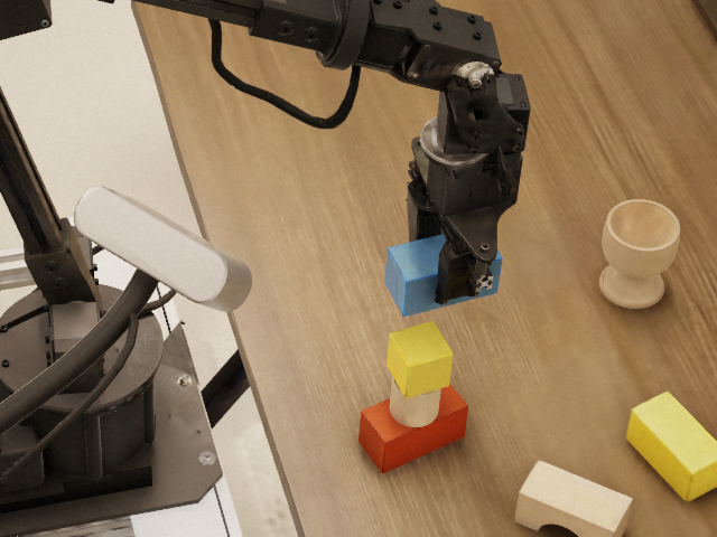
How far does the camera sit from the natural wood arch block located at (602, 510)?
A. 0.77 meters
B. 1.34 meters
B
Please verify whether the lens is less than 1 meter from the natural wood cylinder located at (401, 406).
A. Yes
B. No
B
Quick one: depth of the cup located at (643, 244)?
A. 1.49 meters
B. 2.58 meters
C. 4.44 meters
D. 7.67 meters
A
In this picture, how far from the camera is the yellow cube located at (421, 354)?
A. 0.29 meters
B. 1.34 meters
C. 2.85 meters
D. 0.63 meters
B
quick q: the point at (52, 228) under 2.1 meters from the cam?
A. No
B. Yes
B
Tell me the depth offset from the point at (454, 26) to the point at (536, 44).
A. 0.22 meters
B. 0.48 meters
B
